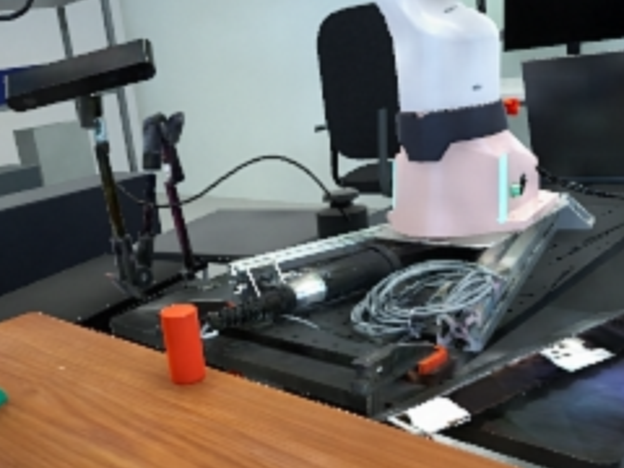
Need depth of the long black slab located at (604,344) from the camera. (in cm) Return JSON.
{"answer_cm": 63.4}

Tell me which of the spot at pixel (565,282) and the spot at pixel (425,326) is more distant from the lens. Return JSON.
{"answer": "spot at pixel (565,282)"}

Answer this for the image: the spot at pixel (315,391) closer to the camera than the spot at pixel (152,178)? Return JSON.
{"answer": true}

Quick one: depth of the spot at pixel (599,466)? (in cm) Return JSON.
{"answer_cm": 48.5}

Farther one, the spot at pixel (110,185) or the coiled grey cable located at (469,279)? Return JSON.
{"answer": "spot at pixel (110,185)"}

